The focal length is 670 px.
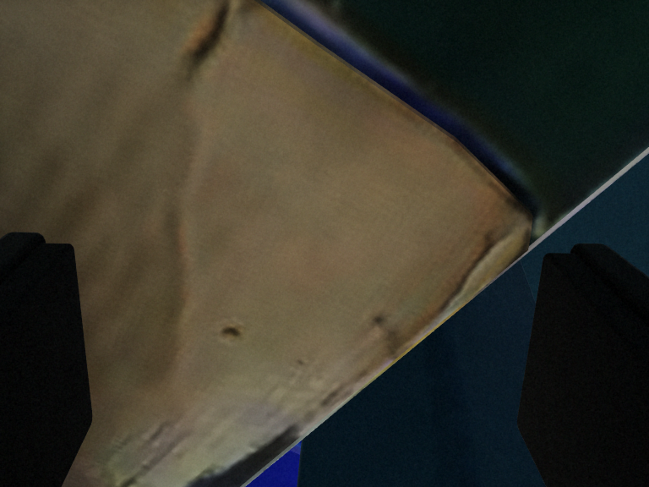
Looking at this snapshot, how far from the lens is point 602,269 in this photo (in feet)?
0.215

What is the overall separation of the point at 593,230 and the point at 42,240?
68.6 centimetres

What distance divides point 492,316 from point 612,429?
0.425 meters

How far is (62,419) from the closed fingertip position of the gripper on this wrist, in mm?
27

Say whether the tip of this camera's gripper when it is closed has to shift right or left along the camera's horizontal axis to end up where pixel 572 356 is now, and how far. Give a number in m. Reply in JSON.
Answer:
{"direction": "right", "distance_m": 0.025}

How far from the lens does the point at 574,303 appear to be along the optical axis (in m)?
0.064

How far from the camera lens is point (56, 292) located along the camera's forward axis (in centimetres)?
6.5

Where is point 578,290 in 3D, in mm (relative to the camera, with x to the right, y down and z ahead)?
(24, 4, 63)

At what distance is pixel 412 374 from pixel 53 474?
33.9 centimetres

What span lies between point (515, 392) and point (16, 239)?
38.3 centimetres

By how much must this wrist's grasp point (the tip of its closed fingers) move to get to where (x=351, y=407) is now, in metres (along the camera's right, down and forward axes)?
(0.019, 0.094, 0.351)

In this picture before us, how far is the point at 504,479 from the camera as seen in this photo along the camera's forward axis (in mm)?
331

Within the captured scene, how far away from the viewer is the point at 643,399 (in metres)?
0.051

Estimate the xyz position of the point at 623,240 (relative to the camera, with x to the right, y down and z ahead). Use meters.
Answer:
(0.306, -0.003, 0.689)

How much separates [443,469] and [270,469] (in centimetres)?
98.0

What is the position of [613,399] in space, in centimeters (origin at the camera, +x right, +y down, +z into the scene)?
(2.4, 1.3, 5.5)

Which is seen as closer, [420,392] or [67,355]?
[67,355]

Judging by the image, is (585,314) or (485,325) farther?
(485,325)

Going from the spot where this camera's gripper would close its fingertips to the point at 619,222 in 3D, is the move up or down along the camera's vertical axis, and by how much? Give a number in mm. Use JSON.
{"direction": "up", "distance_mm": 31}

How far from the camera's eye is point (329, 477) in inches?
15.70

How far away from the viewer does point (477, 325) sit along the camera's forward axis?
17.36 inches

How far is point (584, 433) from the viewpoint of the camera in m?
0.061

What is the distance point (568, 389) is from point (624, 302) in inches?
0.41

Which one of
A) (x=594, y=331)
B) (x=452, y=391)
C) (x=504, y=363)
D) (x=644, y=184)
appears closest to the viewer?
(x=594, y=331)

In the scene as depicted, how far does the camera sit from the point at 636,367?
5.2cm

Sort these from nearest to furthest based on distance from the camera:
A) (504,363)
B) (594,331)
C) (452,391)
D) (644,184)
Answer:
(594,331) < (452,391) < (504,363) < (644,184)

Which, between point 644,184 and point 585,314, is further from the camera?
point 644,184
